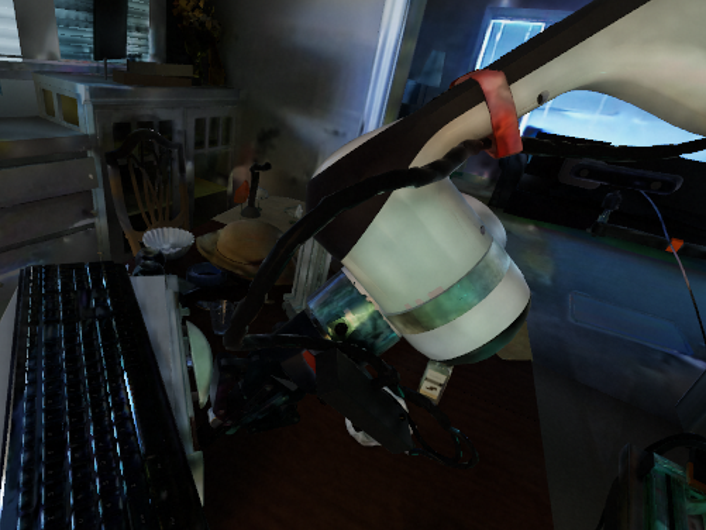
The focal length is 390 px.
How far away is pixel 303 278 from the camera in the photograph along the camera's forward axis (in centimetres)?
86.9

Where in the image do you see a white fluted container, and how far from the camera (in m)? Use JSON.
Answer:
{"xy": [159, 240], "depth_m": 1.057}

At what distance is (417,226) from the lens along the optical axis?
25.5 centimetres

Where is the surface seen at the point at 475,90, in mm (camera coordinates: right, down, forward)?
(68, -103, 247)

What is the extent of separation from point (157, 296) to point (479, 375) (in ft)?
2.23

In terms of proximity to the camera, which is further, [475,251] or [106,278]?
[106,278]

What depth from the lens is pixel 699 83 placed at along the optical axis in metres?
0.24

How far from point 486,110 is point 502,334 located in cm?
13.8

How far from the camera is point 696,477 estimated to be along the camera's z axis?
732 mm

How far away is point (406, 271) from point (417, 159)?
70mm

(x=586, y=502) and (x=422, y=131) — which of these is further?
(x=586, y=502)

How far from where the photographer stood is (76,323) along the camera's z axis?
1.397 feet

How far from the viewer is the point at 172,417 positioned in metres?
0.36

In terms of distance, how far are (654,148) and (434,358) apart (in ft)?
0.62

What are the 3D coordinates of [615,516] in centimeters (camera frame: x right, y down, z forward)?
(42.2, 41.9, 75.0)

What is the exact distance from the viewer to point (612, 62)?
0.24 metres

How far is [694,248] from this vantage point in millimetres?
893

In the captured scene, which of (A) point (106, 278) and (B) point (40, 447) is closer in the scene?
(B) point (40, 447)
